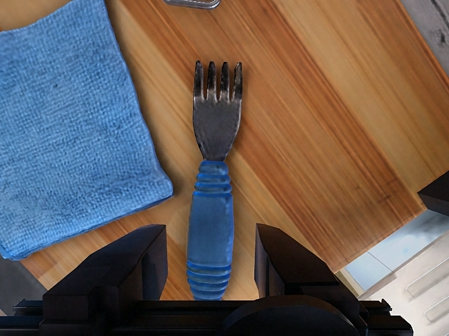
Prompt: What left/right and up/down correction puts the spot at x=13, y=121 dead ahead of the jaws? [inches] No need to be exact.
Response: left by 4in; up by 2in

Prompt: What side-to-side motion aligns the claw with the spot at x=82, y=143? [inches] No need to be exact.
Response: left by 3in

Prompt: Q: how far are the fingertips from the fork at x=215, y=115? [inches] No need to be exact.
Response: 3in

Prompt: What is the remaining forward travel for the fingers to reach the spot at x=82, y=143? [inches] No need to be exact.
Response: 1in

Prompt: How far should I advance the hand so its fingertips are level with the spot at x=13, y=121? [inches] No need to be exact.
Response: 1in

